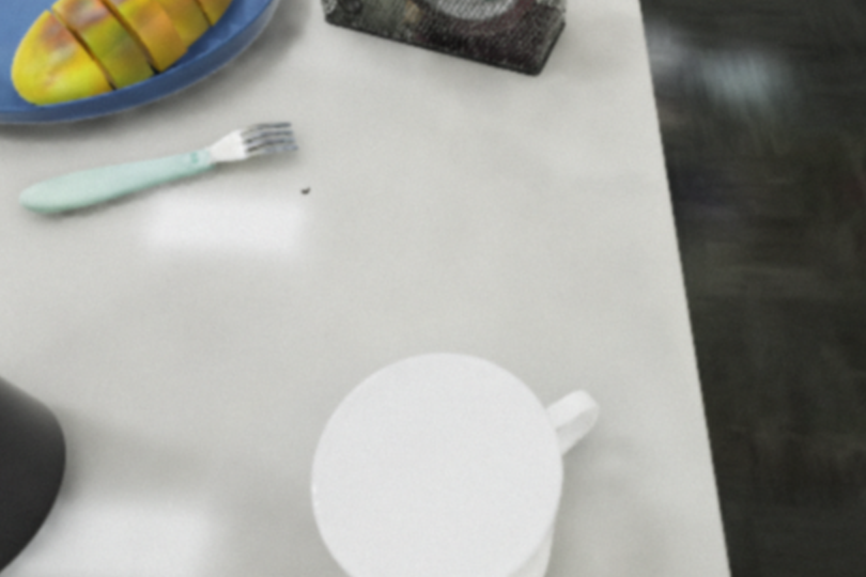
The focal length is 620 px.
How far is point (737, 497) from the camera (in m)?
1.259
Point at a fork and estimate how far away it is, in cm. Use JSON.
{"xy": [166, 170], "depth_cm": 31.8}
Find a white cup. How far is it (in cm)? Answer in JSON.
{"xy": [408, 482], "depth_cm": 15.9}
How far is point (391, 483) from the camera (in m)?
0.158
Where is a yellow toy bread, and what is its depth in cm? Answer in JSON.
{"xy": [100, 31], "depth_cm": 33.9}
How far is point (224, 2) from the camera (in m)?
0.395
